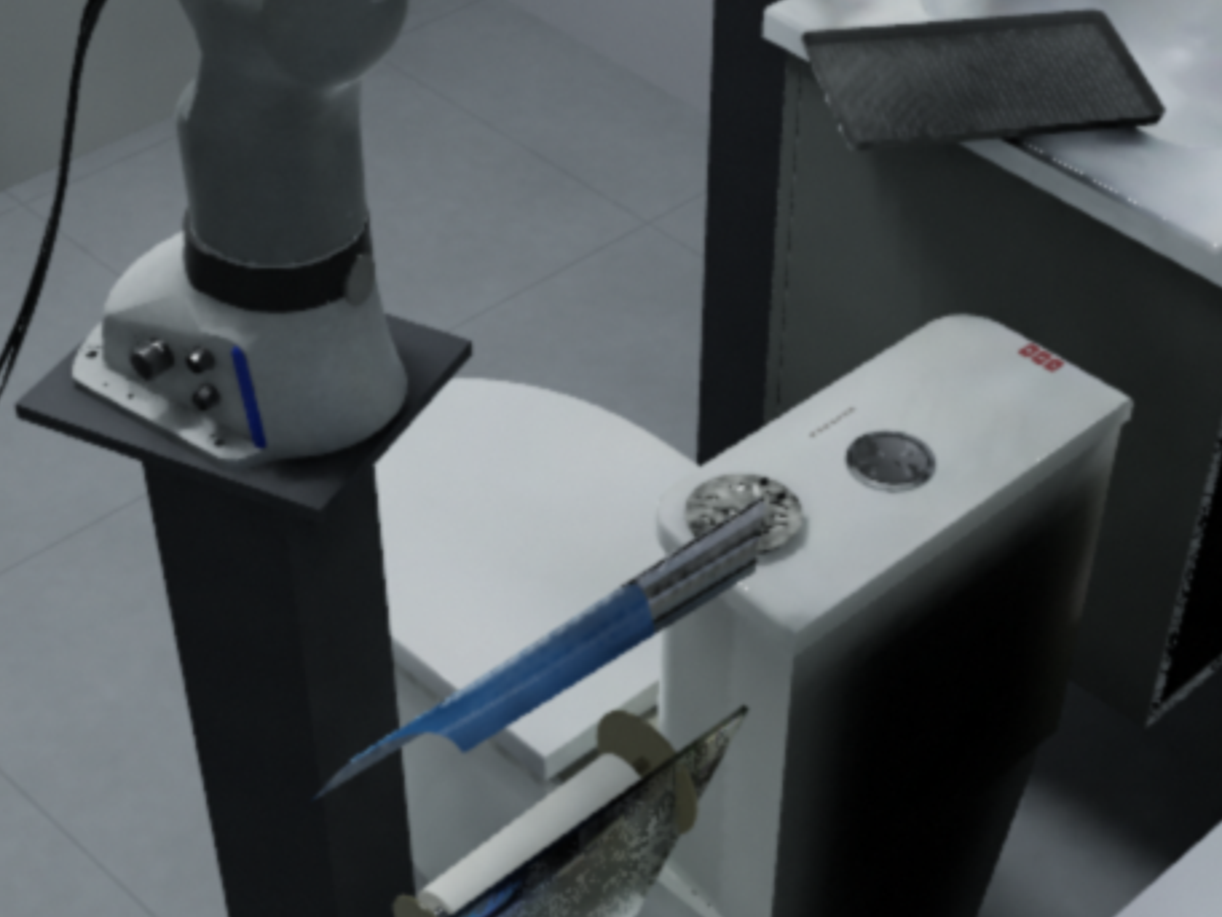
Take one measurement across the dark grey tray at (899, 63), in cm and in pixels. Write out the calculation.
True size ≈ 26.7 cm
Edges: (823, 91), (1138, 67)
Size in pixels = √((1138 − 823)² + (91 − 67)²) = 316 px
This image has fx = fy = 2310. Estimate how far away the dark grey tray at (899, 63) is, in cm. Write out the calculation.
Depth = focal length × true size ÷ size in pixels = 2310 × 26.7 ÷ 316 = 195.2 cm
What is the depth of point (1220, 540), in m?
2.274
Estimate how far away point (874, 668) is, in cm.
165.9
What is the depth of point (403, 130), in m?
3.295
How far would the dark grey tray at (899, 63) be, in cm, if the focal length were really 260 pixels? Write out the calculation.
Depth = focal length × true size ÷ size in pixels = 260 × 26.7 ÷ 316 = 22.0 cm
